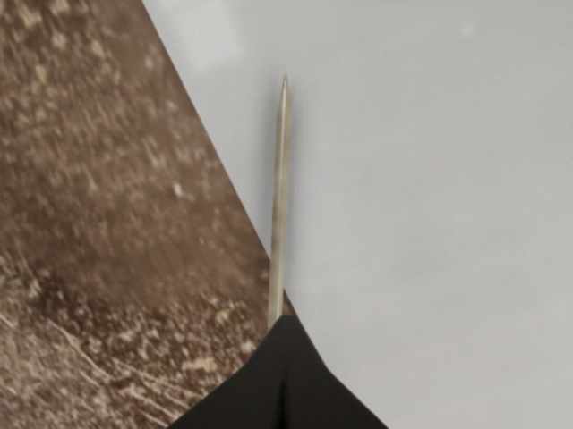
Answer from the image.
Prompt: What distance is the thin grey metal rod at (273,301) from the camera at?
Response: 14.0 cm

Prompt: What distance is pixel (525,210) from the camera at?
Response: 14.0 cm

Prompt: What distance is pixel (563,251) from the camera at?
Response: 14.3 cm

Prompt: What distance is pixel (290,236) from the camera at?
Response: 14.4 cm

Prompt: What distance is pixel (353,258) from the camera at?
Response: 14.6 cm

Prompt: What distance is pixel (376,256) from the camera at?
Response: 14.5 cm

